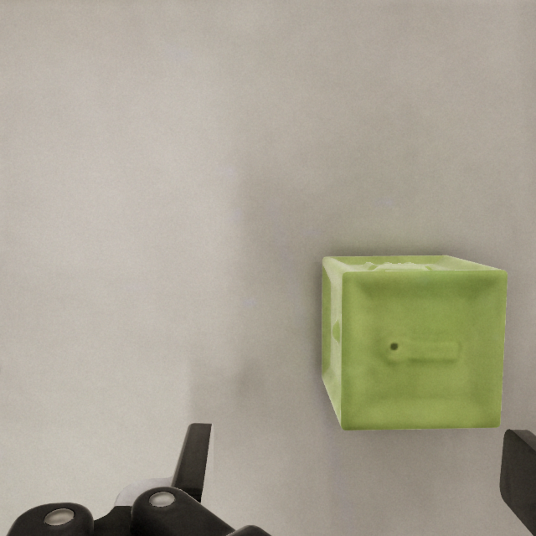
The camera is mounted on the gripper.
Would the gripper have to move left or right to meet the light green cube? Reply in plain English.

Should be right.

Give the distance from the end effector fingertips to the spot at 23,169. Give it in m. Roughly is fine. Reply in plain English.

Distance is 0.17 metres.

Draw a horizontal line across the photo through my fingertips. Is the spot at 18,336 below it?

No.

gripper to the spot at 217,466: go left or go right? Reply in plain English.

Left, as far as I can tell.

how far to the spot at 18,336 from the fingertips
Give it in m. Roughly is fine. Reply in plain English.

Roughly 0.15 metres.

